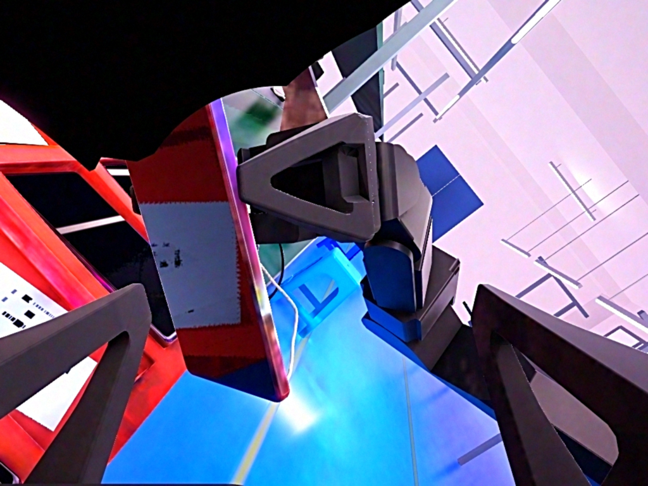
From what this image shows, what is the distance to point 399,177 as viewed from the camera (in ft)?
1.014

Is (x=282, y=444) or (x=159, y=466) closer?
(x=159, y=466)

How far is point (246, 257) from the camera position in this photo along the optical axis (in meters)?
0.181

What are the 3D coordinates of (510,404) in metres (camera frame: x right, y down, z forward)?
(0.047, 0.041, 0.106)

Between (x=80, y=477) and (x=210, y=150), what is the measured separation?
120 millimetres

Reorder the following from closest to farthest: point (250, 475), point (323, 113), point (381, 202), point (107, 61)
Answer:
point (107, 61) < point (323, 113) < point (381, 202) < point (250, 475)

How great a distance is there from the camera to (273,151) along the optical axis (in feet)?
0.610

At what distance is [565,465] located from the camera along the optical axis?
0.098 metres

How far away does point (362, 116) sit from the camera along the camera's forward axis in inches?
8.60

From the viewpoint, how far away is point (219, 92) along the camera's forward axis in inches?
0.65

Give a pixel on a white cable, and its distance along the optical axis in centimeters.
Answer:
[285, 295], 43.0 centimeters

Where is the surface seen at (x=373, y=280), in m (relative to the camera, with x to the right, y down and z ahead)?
(0.049, 0.038, 0.423)

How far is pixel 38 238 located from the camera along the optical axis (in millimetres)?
267

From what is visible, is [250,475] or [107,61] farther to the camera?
[250,475]

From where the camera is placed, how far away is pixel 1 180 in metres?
0.274

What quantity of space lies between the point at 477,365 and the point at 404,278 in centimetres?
23.2
